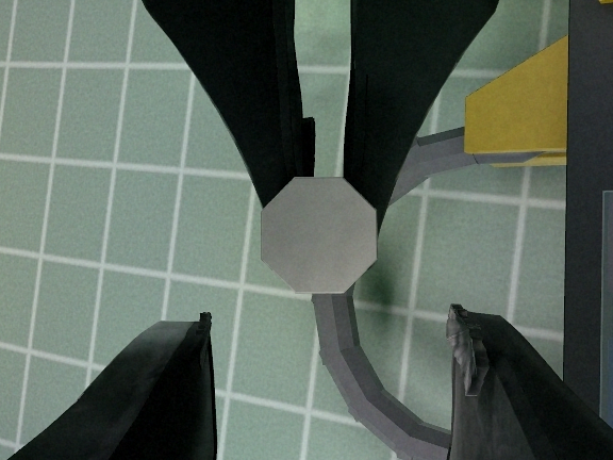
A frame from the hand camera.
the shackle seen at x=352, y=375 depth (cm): 32
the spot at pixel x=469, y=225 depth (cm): 34
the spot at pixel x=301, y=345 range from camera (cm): 37
